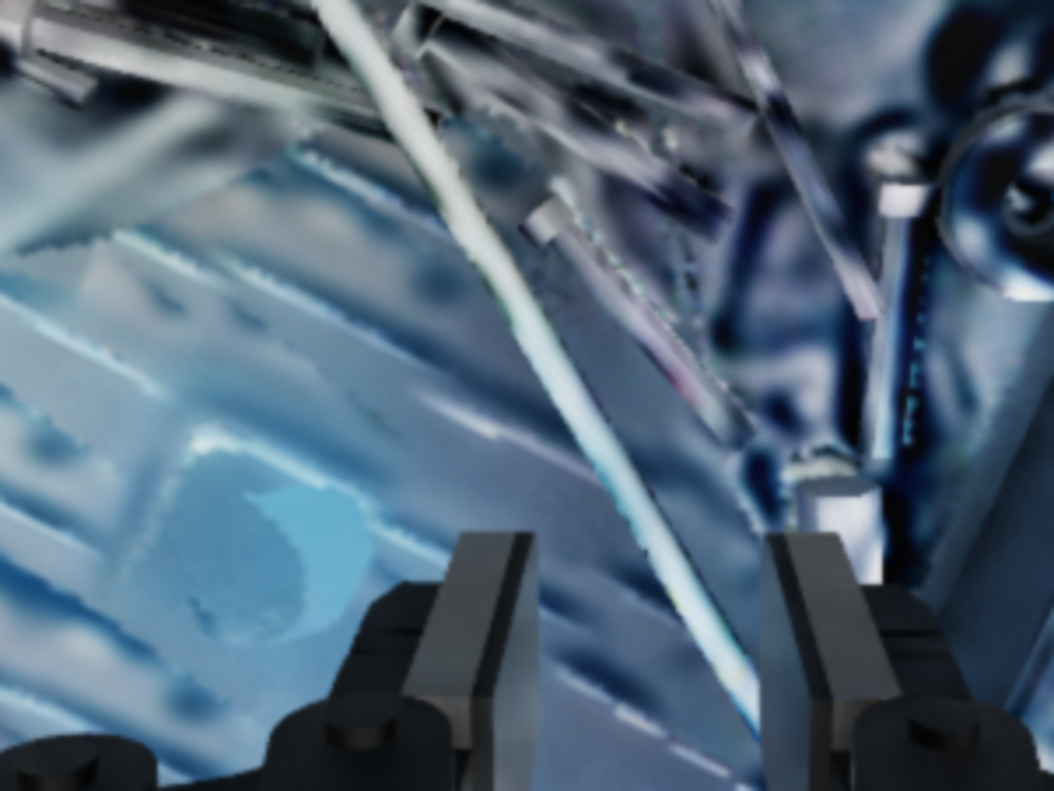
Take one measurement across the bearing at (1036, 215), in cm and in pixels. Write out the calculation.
Actual span ≈ 2.5 cm
Opposite edges: (1036, 105), (1036, 300)
Apparent span = 300 - 105 = 195 px
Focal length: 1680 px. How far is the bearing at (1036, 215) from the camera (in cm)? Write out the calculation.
Distance from the camera = focal length * actual span / apparent span = 1680 * 2.5 / 195 = 21.5 cm
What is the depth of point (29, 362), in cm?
22.9
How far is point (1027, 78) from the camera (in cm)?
22.1
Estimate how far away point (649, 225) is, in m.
0.225
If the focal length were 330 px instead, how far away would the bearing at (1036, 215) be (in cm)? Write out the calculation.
Distance from the camera = focal length * actual span / apparent span = 330 * 2.5 / 195 = 4.2 cm
